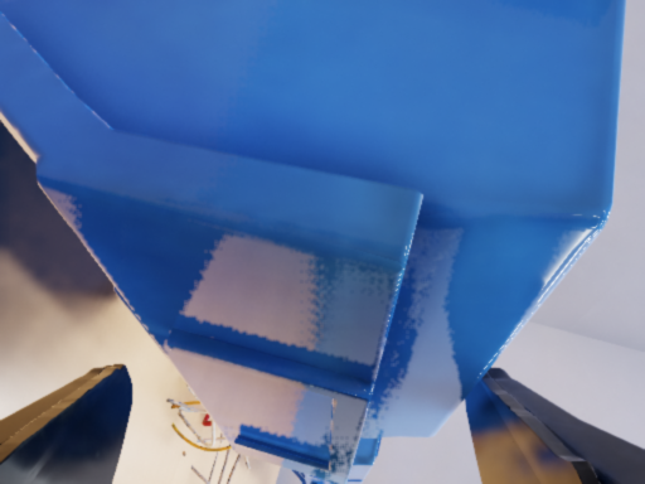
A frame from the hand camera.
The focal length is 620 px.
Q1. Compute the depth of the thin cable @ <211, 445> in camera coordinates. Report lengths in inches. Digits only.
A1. 11.6

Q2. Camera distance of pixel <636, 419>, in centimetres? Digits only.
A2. 98.4

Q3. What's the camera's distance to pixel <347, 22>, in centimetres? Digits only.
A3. 8.0

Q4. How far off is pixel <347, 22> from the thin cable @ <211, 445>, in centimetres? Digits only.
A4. 25.5

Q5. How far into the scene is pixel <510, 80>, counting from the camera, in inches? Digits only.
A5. 3.0

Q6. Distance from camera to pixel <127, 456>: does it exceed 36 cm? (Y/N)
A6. N

